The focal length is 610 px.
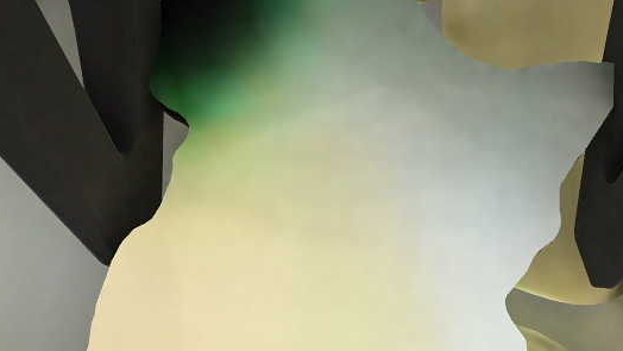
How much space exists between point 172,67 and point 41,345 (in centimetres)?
7.1

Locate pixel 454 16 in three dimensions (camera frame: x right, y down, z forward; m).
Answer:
(0.032, -0.035, 0.132)

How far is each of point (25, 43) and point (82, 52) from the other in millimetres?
24

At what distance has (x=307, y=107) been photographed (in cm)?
8.9

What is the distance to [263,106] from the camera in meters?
0.09

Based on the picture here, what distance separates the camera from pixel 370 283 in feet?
0.24

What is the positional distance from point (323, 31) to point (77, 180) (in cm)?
4.0

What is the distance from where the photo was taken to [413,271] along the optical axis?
0.243 ft

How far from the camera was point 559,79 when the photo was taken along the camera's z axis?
86 millimetres

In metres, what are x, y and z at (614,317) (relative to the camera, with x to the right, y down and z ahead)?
(0.066, 0.031, 0.123)

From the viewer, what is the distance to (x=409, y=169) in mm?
81

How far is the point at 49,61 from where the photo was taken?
0.226 feet

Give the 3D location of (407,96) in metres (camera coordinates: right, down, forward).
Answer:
(0.014, -0.011, 0.087)

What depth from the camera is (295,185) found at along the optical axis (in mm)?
82

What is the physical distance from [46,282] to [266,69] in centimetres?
7.5

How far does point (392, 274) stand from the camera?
0.243 feet
